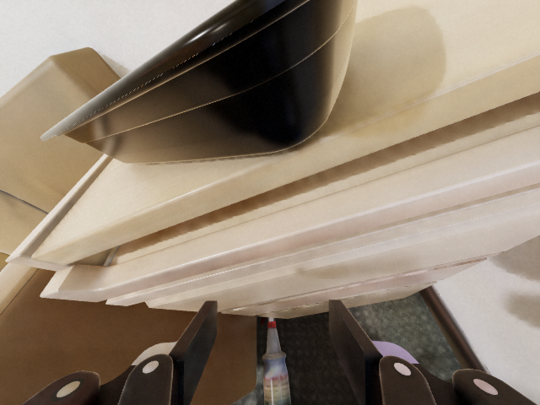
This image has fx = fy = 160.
What distance separates the spot at pixel (515, 141) from the camera, in mm? -> By my estimate, the spot at pixel (515, 141) is 75 mm from the camera.
Depth order question: does the black tray at pixel (244, 59) come after the drawer at pixel (445, 270) going away from the camera? Answer yes or no. -> no
How far does the spot at pixel (537, 233) lie from the point of view of this shot, in mm? -> The spot at pixel (537, 233) is at a depth of 140 mm.
Which would the camera see as farther away: the spot at pixel (8, 395) or the spot at pixel (79, 102)? -> Between the spot at pixel (8, 395) and the spot at pixel (79, 102), the one lying at greater depth is the spot at pixel (79, 102).
nearer the camera? the spot at pixel (438, 35) or the spot at pixel (9, 356) -> Checking the spot at pixel (438, 35) against the spot at pixel (9, 356), the one with less depth is the spot at pixel (438, 35).
What is the distance between the black tray at pixel (244, 59) and the drawer at pixel (445, 270), measured point to point, in mm? -> The black tray at pixel (244, 59) and the drawer at pixel (445, 270) sit about 339 mm from each other.
How far away from the viewer does the spot at pixel (350, 190) sit, in mm? -> The distance between the lens and the spot at pixel (350, 190) is 91 mm.
